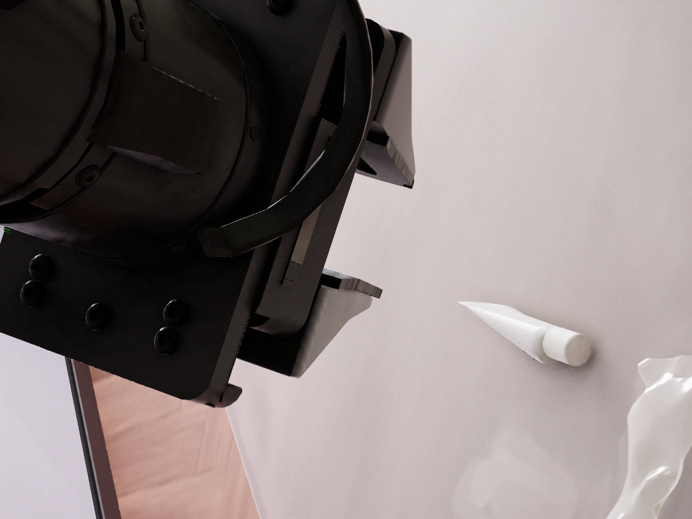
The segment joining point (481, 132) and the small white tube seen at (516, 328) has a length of 10.7 cm.
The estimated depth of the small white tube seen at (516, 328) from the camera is 56.2 cm.
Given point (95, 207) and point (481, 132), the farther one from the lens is point (481, 132).
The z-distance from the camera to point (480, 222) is 63.0 cm.
